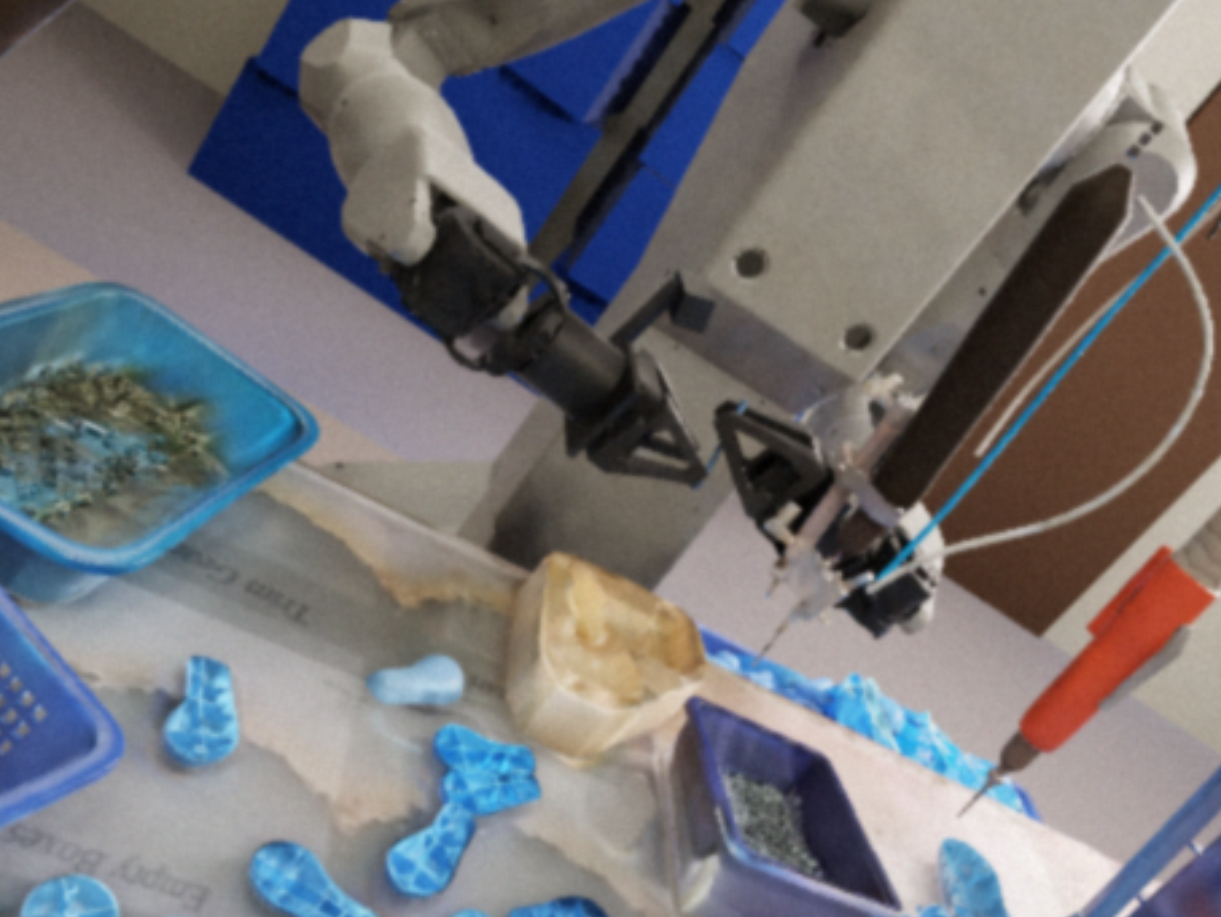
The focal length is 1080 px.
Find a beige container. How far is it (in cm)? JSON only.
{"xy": [606, 654], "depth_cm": 83.8}
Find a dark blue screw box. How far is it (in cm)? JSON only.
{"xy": [805, 775], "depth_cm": 86.1}
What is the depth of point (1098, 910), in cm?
97.6
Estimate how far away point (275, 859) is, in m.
0.549
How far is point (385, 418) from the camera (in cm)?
233.4
